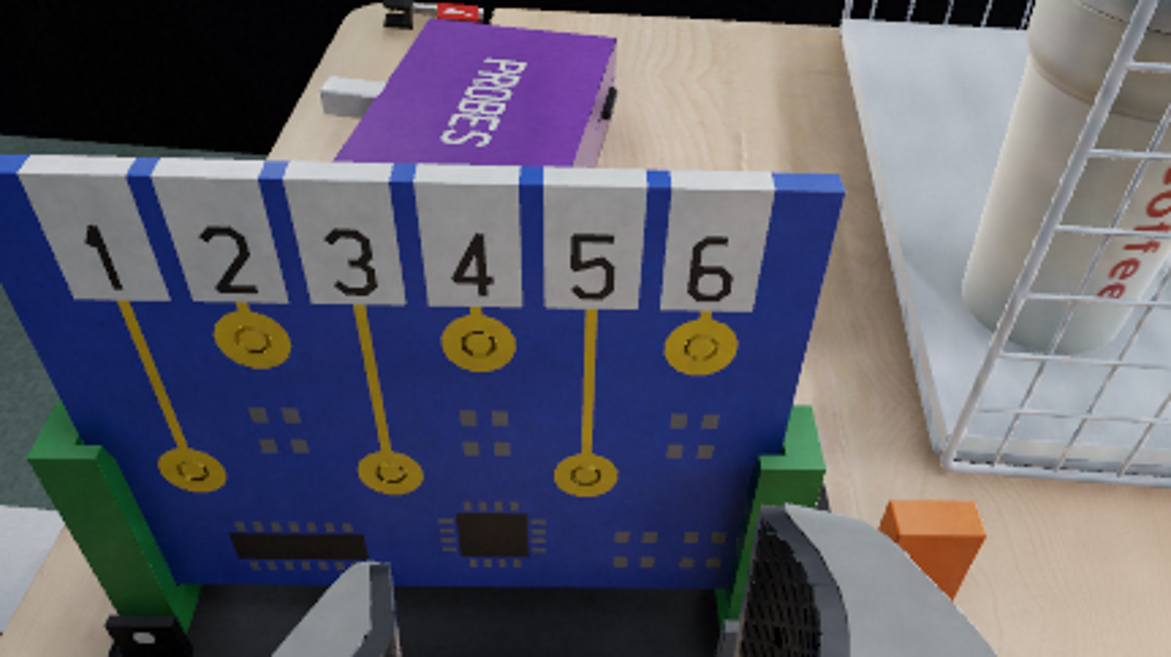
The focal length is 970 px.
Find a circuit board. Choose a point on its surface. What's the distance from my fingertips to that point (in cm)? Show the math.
Where the fingertips would meet: pixel (569, 581), depth ≈ 13.1 cm
Circuit board: pixel (229, 416), depth ≈ 24.1 cm
Forward = object depth - fingertip depth = 24.1 - 13.1 = 11.0 cm
Right of the fingertips ≈ -8.8 cm
Down from the fingertips ≈ -2.8 cm
Total distance = sqrt(forward^2 + right^2 + down^2) = sqrt(11.0^2 + (-8.8)^2 + (-2.8)^2) = 14.4 cm
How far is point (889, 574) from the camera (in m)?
0.091
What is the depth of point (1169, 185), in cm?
34.2
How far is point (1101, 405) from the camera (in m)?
0.386
